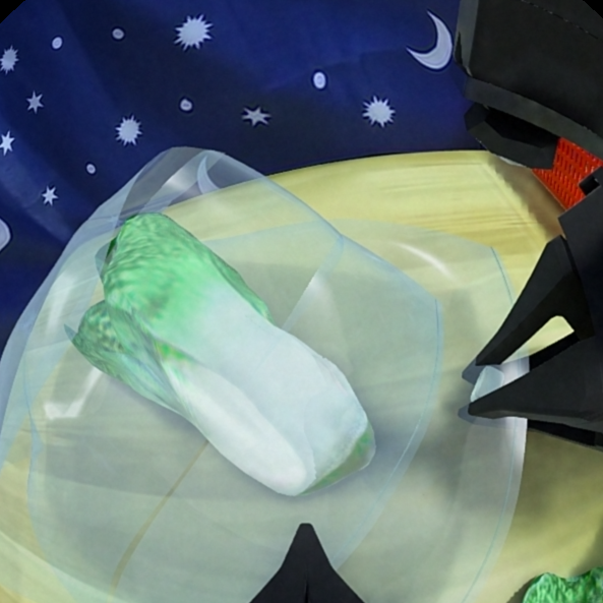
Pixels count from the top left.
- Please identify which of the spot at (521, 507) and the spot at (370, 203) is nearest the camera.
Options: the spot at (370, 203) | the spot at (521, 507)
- the spot at (521, 507)
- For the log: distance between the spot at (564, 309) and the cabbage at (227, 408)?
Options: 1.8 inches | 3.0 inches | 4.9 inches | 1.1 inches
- 4.9 inches
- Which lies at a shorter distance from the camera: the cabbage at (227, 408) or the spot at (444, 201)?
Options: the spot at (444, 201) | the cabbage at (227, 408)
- the cabbage at (227, 408)
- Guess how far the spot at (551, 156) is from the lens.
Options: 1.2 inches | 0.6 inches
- 1.2 inches
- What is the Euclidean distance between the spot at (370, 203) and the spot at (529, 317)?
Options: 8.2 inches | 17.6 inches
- 8.2 inches
